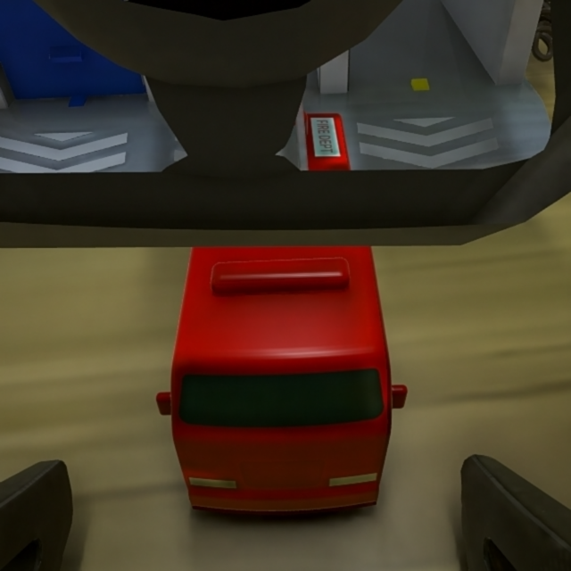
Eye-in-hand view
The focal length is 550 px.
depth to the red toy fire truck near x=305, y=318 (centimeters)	10
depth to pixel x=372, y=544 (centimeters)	11
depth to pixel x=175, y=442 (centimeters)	10
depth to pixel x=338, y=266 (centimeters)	10
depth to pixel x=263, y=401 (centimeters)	10
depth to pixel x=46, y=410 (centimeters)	14
